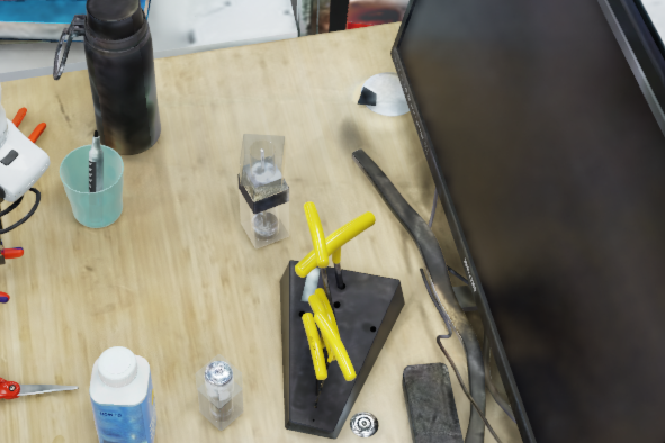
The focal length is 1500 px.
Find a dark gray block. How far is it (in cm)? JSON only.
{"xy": [425, 431], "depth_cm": 159.0}
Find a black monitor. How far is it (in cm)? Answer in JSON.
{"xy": [625, 292], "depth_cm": 134.2}
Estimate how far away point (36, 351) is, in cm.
171.2
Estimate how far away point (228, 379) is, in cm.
158.5
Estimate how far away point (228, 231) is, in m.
1.821
